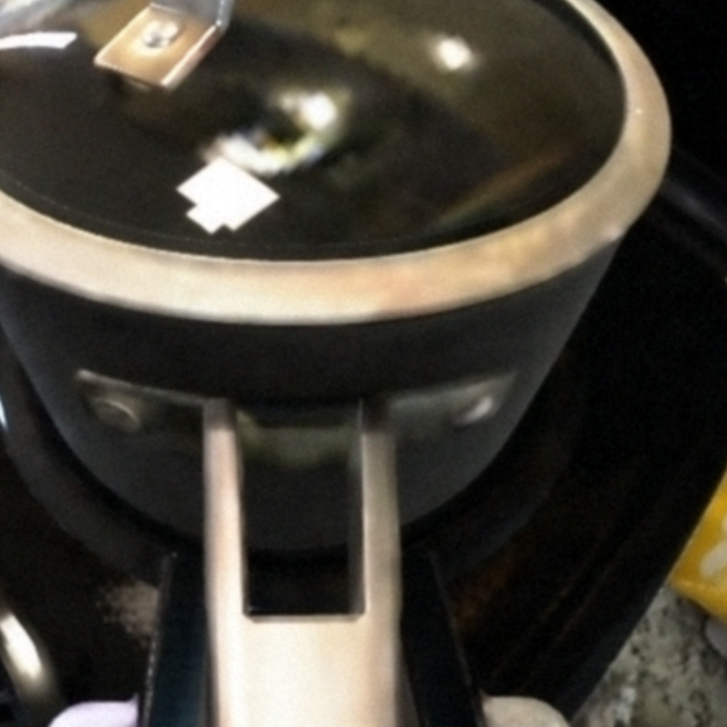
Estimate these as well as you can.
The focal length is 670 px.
| farther object (the spot at pixel x=154, y=368 | the spot at pixel x=567, y=432) | The spot at pixel x=567, y=432 |
| closest to lens, the spot at pixel x=384, y=340 or the spot at pixel x=250, y=572 | The spot at pixel x=384, y=340 |
| the spot at pixel x=357, y=626 distance to camera | 8.3 cm |
| spatial distance the spot at pixel x=357, y=626 to the spot at pixel x=567, y=432 | 16.8 cm |
| the spot at pixel x=454, y=274 camera depth | 9.6 cm |
